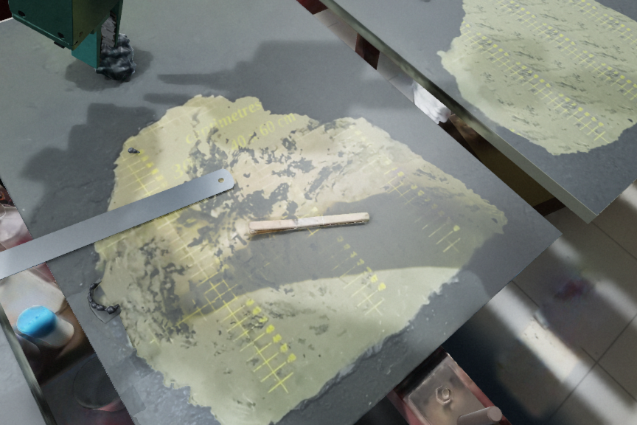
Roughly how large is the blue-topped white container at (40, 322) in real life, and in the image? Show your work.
Real span ≈ 11.8 cm
Endpoints: (20, 314), (72, 337)
Span in the image = √((72 - 20)² + (337 - 314)²) = 57 px
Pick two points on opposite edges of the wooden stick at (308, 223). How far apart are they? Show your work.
Real span ≈ 11.5 cm
Endpoints: (248, 228), (369, 218)
Span in the image = √((369 - 248)² + (228 - 218)²) = 121 px
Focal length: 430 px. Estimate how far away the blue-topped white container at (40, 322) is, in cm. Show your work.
Depth = focal length · real span / span in the image = 430 · 11.8 / 57 = 89.0 cm
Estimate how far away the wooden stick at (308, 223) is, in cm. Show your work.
Depth = focal length · real span / span in the image = 430 · 11.5 / 121 = 40.9 cm
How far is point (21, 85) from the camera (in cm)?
47.3
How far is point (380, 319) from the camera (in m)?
0.376
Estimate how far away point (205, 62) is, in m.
0.516
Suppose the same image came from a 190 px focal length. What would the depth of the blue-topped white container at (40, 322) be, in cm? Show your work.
Depth = focal length · real span / span in the image = 190 · 11.8 / 57 = 39.3 cm
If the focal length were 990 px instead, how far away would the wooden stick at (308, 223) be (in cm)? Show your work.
Depth = focal length · real span / span in the image = 990 · 11.5 / 121 = 94.1 cm
